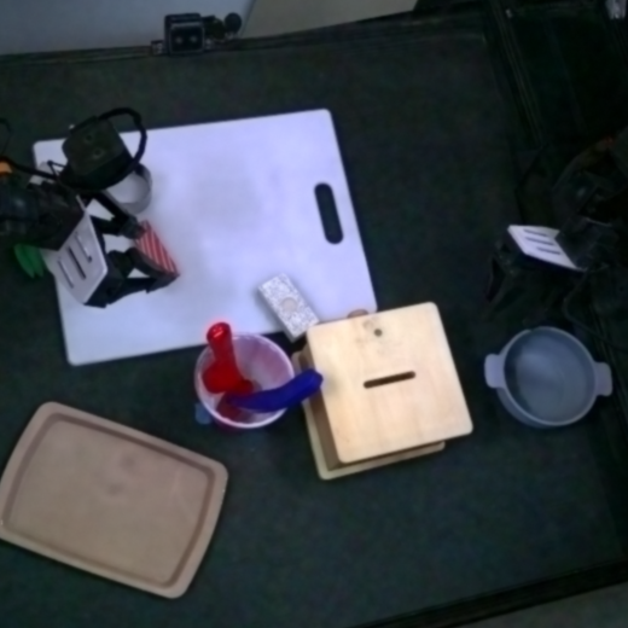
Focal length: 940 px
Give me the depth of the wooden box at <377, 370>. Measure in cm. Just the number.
98.5
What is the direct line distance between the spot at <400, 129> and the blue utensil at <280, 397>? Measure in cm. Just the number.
43.8
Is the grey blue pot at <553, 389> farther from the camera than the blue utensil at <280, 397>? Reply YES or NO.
YES
